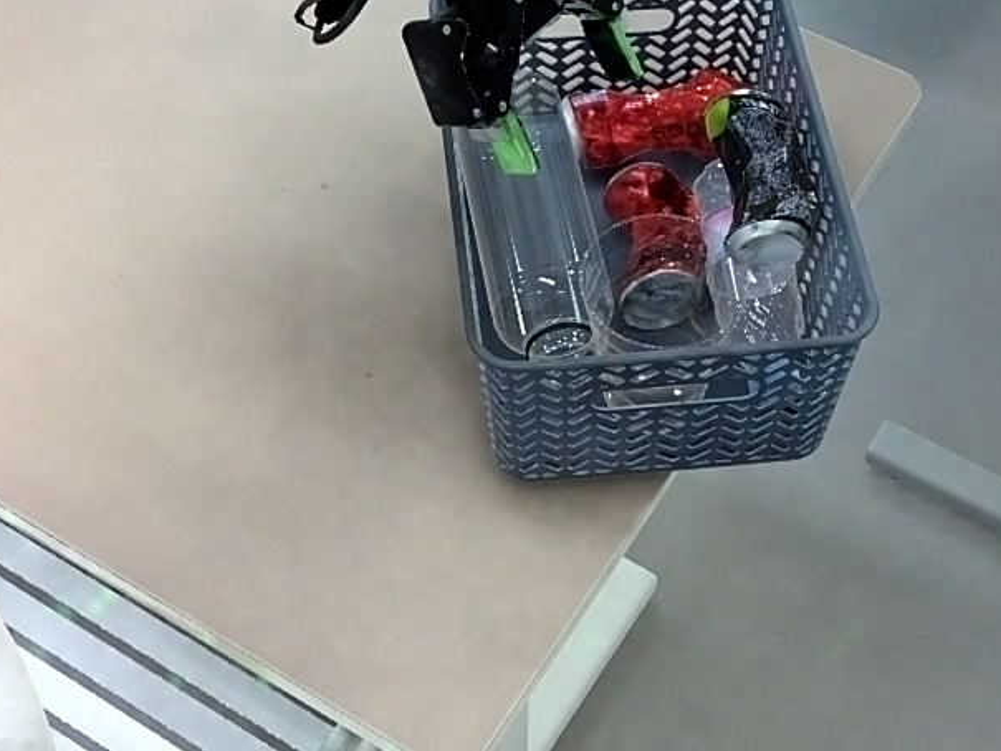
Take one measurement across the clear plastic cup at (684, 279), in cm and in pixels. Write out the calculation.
True span ≈ 9.5 cm
Opposite edges: (580, 288), (747, 274)
Span in pixels = √((747 − 580)² + (288 − 274)²) = 168 px
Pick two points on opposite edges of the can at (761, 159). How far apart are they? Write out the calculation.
True span ≈ 11.4 cm
Opposite edges: (748, 89), (782, 268)
Span in pixels = √((782 − 748)² + (268 − 89)²) = 182 px
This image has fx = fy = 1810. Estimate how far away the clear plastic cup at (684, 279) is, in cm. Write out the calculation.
Depth = focal length × true span ÷ span in pixels = 1810 × 9.5 ÷ 168 = 102.4 cm
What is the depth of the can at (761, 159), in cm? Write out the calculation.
Depth = focal length × true span ÷ span in pixels = 1810 × 11.4 ÷ 182 = 113.4 cm
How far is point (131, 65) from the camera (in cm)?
126.5
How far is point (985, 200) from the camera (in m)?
2.351
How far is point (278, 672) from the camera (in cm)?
97.7
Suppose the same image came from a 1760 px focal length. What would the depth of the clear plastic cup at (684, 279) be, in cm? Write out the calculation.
Depth = focal length × true span ÷ span in pixels = 1760 × 9.5 ÷ 168 = 99.5 cm
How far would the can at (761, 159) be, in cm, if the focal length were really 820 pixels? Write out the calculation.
Depth = focal length × true span ÷ span in pixels = 820 × 11.4 ÷ 182 = 51.4 cm
